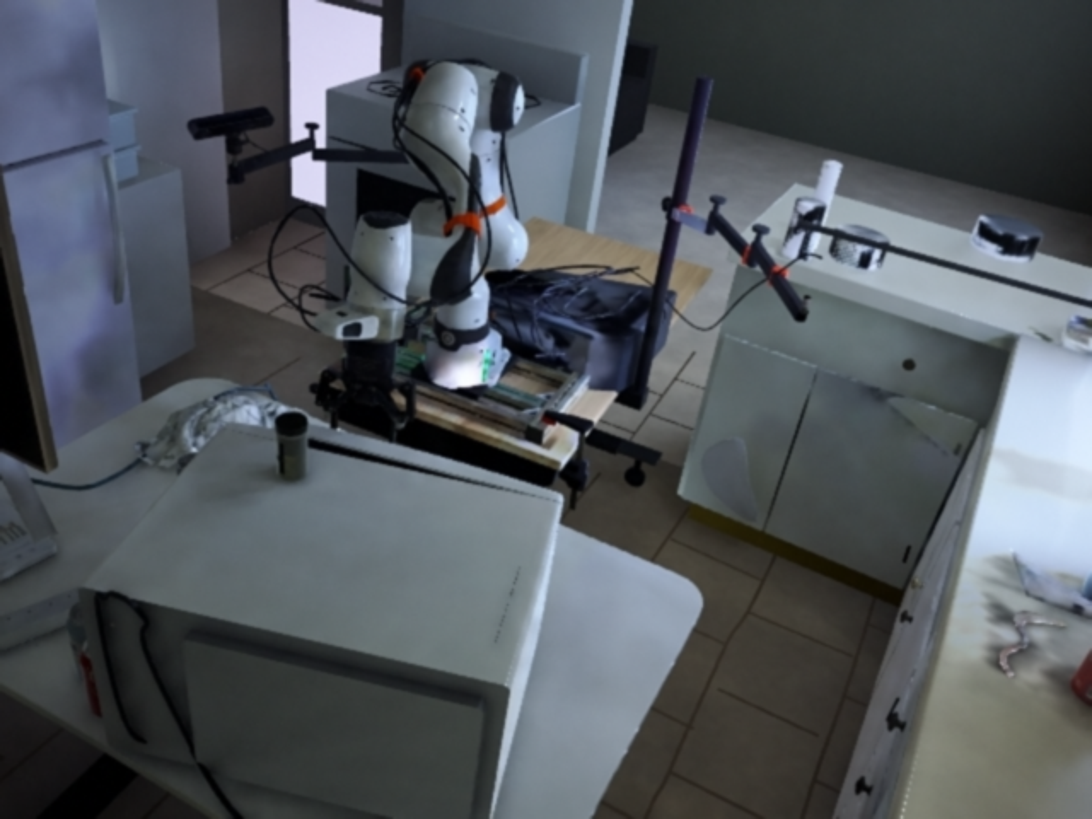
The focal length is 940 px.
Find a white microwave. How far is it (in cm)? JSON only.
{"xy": [280, 616], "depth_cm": 111.8}
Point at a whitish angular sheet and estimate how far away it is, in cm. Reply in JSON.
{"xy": [1034, 586], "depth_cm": 149.8}
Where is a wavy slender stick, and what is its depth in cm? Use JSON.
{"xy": [1031, 620], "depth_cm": 143.3}
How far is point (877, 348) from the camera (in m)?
2.545
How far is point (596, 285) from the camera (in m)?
2.356
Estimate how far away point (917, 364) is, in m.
2.512
